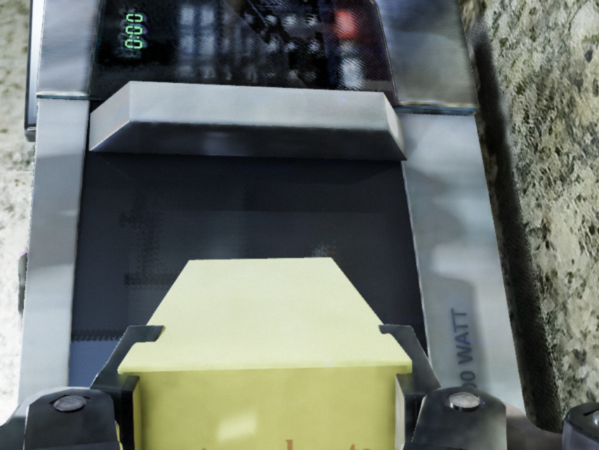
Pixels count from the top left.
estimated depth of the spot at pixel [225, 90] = 41cm.
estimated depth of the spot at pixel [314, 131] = 42cm.
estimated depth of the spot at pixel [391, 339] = 14cm.
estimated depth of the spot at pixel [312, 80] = 47cm.
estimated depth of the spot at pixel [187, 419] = 13cm.
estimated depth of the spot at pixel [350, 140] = 43cm.
